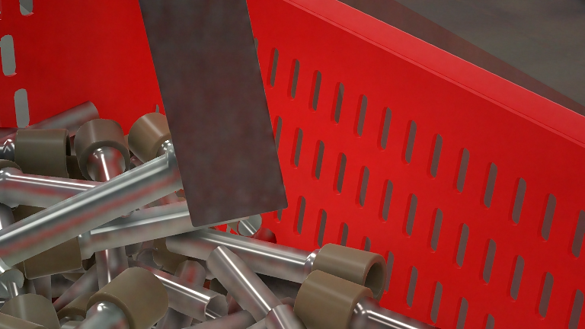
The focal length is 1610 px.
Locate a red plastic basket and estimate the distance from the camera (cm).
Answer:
[372, 71], 59.8 cm

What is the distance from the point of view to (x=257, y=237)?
25.35 inches

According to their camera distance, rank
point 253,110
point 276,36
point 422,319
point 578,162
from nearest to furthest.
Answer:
point 253,110
point 578,162
point 422,319
point 276,36

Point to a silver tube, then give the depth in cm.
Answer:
(124, 193), 49.8 cm

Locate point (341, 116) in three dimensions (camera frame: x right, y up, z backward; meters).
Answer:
(0.019, 0.018, -0.616)

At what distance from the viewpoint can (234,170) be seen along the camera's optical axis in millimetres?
485

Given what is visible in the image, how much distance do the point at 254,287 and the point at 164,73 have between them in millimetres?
140

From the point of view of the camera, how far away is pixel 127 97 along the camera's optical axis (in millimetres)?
734

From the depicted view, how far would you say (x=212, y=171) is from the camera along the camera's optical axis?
48.4 cm

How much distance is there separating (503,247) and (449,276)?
0.101 ft

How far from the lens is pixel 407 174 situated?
1.929 feet

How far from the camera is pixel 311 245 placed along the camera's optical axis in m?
0.64

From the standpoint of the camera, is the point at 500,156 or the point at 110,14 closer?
the point at 500,156

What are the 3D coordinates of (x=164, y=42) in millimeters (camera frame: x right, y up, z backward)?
(-37, 35, -464)

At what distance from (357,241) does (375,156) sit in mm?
35

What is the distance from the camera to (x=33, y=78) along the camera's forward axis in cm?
72.9

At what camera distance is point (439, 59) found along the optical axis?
1.910 feet

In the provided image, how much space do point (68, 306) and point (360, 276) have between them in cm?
10.8

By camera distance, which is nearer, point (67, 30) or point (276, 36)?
point (276, 36)
